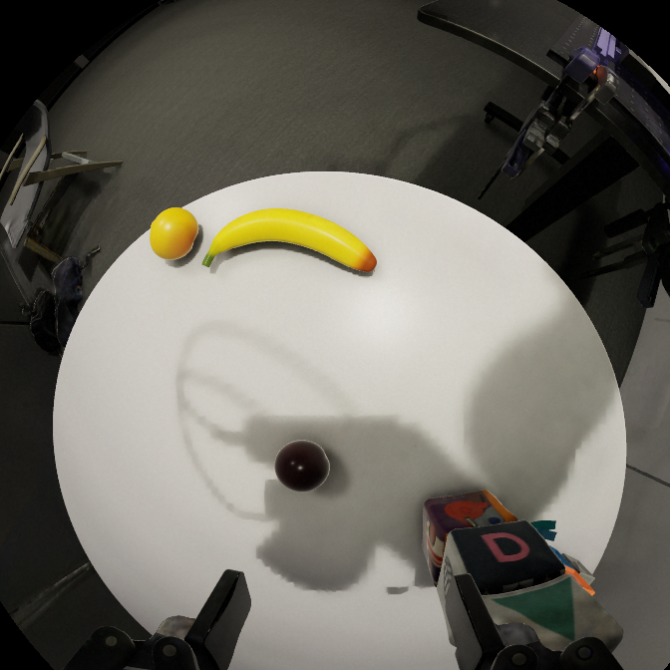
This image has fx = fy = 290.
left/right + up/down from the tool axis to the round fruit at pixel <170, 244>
Jog 195 mm left and 203 mm up.
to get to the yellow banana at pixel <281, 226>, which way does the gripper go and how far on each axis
To get to the yellow banana at pixel <281, 226>: 70 mm left, 208 mm up and 177 mm forward.
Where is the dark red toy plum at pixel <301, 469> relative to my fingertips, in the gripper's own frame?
In the tool frame, the offset from the fingertips to the dark red toy plum at pixel <301, 469> is 47 mm left, 19 mm down and 154 mm forward.
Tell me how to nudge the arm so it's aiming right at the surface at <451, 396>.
Needs 101 mm right and 39 mm up to point at the surface at <451, 396>.
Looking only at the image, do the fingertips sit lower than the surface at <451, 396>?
Yes.
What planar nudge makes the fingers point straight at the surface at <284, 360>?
The move is 72 mm left and 76 mm up.
